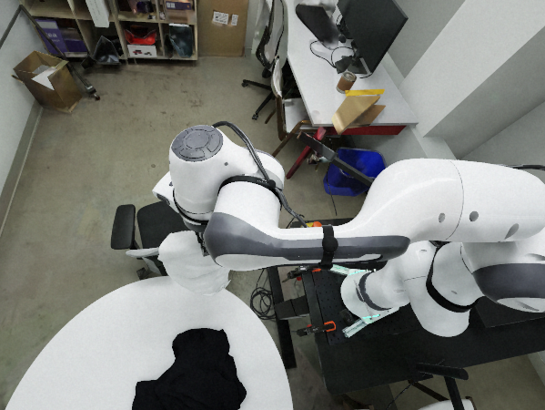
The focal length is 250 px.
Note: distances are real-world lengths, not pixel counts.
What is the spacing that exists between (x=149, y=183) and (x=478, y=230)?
6.545 feet

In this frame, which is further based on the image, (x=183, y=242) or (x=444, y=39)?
(x=444, y=39)

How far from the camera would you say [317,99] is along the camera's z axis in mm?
1639

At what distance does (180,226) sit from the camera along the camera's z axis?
4.603 feet

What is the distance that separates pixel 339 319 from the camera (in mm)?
977

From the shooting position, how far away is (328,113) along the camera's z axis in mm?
1605

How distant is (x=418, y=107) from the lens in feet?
5.792

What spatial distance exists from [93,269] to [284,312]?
1236 mm

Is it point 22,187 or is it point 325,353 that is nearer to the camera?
point 325,353

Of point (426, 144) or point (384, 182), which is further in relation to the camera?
point (426, 144)

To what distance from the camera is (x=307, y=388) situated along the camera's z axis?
159.6 centimetres

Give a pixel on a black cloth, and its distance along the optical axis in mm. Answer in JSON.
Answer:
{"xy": [204, 395], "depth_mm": 818}

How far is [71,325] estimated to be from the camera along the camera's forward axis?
85.8 centimetres

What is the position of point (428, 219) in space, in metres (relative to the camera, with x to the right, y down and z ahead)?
(0.180, 0.013, 0.314)

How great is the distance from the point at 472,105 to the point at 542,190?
1.630m

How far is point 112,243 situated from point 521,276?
1.325 m

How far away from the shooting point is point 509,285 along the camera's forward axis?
361mm

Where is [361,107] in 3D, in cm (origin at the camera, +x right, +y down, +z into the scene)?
(55.7, -63.2, 159.8)
